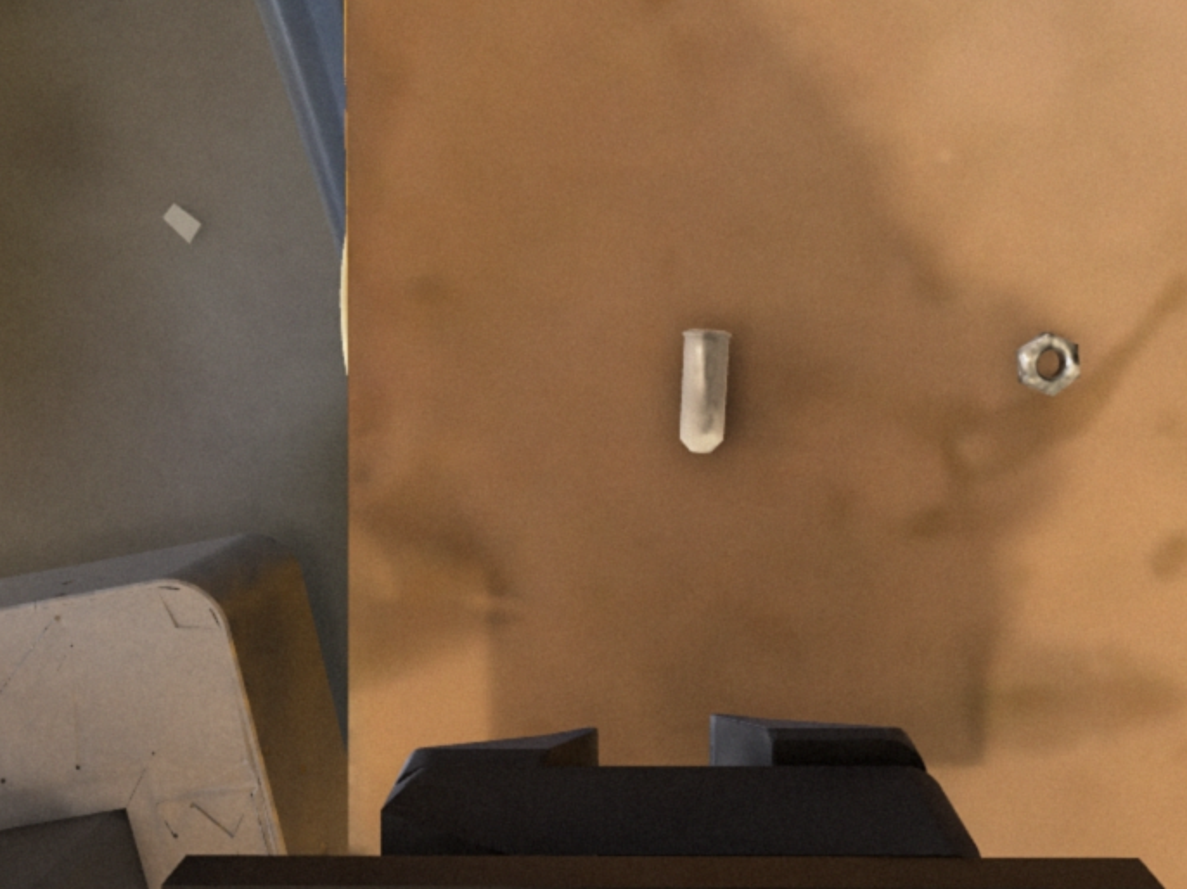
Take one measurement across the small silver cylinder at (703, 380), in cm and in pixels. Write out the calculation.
Real size ≈ 2.5 cm
Opposite edges: (698, 452), (707, 330)
Apparent size = sqrt((707 - 698)^2 + (452 - 330)^2) = 122 px
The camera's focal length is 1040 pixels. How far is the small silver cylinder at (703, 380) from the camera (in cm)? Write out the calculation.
Distance = focal length * real size / apparent size = 1040 * 2.5 / 122 = 21.3 cm
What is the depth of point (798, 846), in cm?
11.7
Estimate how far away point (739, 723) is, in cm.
16.2
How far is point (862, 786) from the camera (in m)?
0.129
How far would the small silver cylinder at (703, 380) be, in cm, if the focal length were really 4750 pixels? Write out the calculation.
Distance = focal length * real size / apparent size = 4750 * 2.5 / 122 = 97.3 cm
